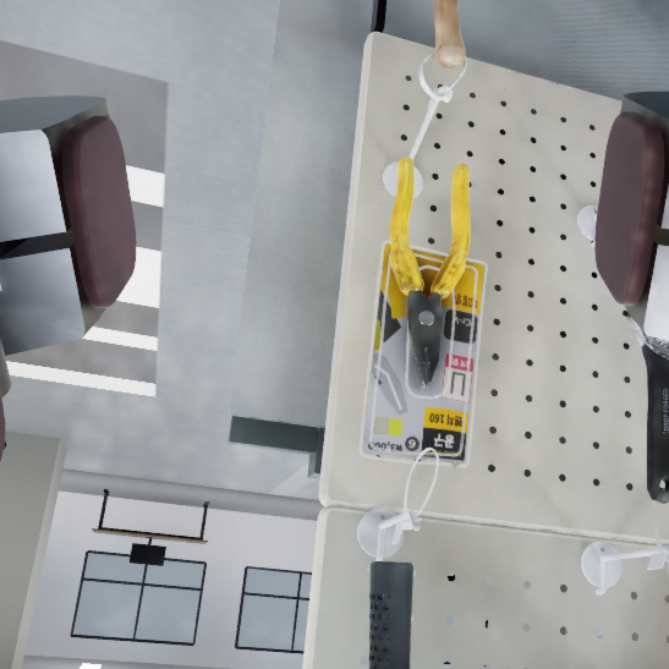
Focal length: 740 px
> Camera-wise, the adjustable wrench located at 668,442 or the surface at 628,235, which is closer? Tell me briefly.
The surface at 628,235 is closer.
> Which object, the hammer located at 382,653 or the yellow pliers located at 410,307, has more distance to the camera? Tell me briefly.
The yellow pliers is further.
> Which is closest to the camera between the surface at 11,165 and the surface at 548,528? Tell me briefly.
I'd say the surface at 11,165.
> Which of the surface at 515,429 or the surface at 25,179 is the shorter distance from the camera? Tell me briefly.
Closer: the surface at 25,179
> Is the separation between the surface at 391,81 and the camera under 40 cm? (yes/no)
no
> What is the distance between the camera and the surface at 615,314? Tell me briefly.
The depth is 60.3 cm.
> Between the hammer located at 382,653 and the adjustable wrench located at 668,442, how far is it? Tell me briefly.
Looks like 23.5 cm.
